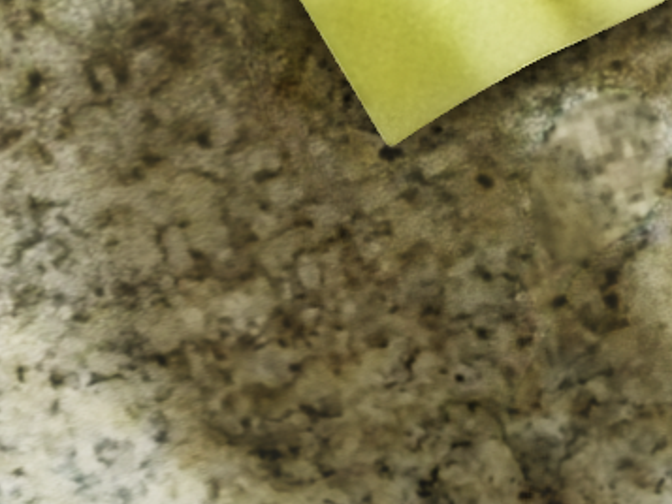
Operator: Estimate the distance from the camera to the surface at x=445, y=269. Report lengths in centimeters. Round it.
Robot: 49
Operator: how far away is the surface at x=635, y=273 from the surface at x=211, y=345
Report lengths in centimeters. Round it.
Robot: 15
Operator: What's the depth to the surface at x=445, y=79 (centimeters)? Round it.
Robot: 45
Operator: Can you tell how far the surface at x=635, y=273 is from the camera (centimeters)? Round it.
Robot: 49
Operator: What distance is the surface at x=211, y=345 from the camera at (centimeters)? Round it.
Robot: 50
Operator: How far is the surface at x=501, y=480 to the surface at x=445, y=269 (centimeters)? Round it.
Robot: 8
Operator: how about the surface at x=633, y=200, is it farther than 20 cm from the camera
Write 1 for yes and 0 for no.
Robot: 1
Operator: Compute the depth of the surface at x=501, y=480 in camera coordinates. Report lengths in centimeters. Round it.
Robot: 51
